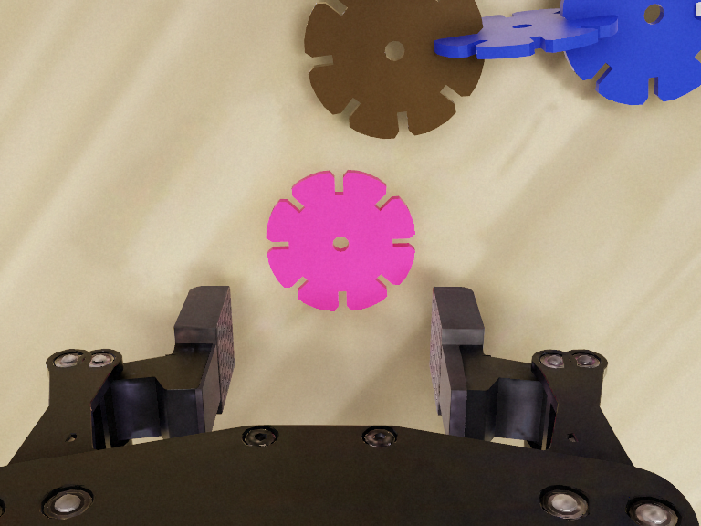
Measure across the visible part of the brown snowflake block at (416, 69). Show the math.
True size ≈ 3.1 cm
Edges: (310, 69), (481, 69)
Size in the image = 481 − 310 = 171 px
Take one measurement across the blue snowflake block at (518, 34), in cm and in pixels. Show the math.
True size ≈ 3.1 cm
Edges: (434, 45), (617, 22)
Size in the image = √((617 − 434)² + (45 − 22)²) = 184 px
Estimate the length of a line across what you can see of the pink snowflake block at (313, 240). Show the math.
True size ≈ 2.6 cm
Edges: (270, 240), (392, 240)
Size in the image = 392 − 270 = 122 px
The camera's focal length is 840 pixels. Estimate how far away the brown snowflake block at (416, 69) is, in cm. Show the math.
Depth = focal length × true size ÷ size in the image = 840 × 3.1 ÷ 171 = 15.2 cm
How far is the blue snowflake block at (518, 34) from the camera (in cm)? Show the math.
Depth = focal length × true size ÷ size in the image = 840 × 3.1 ÷ 184 = 14.2 cm
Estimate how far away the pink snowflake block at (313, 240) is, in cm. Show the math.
Depth = focal length × true size ÷ size in the image = 840 × 2.6 ÷ 122 = 17.9 cm
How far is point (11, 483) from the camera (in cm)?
10.4
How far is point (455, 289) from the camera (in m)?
0.165
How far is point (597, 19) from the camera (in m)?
0.145
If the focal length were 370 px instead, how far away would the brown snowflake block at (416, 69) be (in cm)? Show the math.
Depth = focal length × true size ÷ size in the image = 370 × 3.1 ÷ 171 = 6.7 cm
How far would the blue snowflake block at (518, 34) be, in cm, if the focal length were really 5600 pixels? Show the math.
Depth = focal length × true size ÷ size in the image = 5600 × 3.1 ÷ 184 = 94.3 cm
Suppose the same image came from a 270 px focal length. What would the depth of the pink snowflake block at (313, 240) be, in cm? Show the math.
Depth = focal length × true size ÷ size in the image = 270 × 2.6 ÷ 122 = 5.8 cm
